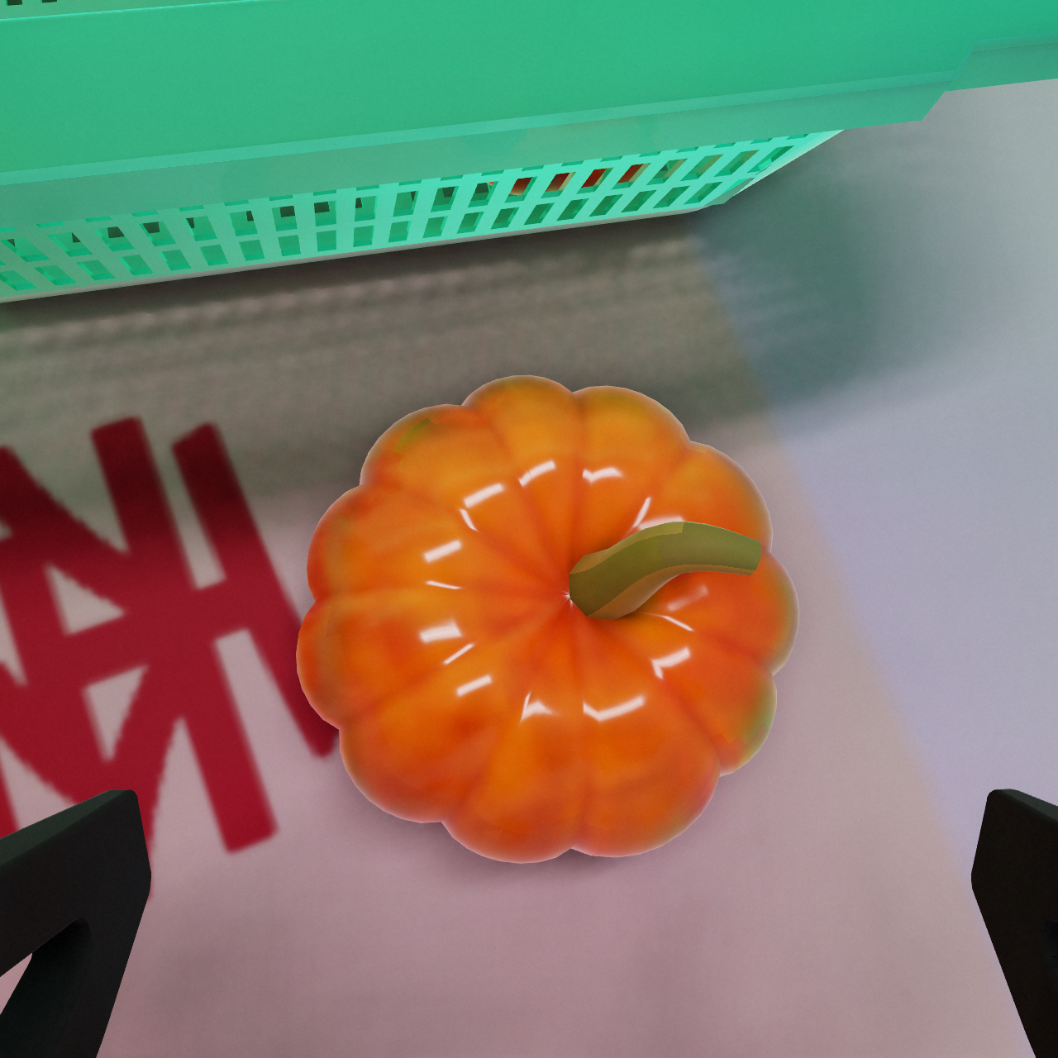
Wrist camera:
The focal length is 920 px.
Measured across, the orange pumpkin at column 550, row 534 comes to 8.0cm.
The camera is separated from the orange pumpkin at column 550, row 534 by 14.7cm.
